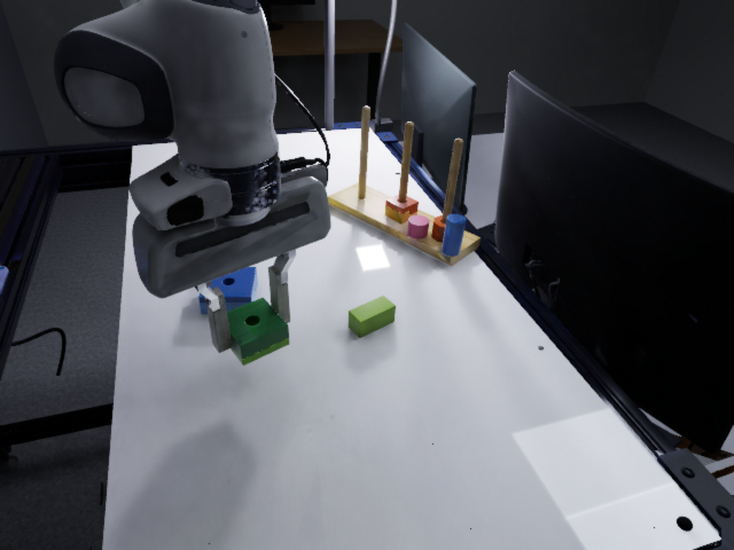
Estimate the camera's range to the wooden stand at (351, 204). Close to 37.1 in.
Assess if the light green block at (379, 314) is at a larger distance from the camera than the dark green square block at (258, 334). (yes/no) yes
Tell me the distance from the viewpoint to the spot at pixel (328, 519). It's roughly 19.5 in from the lens.
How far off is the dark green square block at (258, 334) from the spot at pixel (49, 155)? Looks like 32.7 in.
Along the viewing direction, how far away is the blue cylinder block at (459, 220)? I'd say 31.4 in.
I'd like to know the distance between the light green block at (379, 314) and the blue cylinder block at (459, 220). My estimate is 8.3 in.
